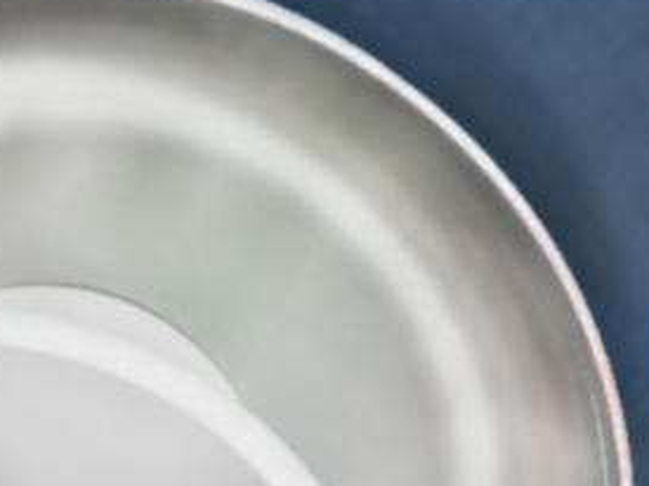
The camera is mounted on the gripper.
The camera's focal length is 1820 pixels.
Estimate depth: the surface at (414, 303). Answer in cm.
22.7cm
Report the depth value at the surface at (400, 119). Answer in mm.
215mm
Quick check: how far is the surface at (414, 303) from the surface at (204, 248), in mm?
27mm
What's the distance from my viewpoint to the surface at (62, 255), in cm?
22.4cm
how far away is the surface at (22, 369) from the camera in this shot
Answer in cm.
21.9cm
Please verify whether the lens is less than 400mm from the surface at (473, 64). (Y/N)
Y
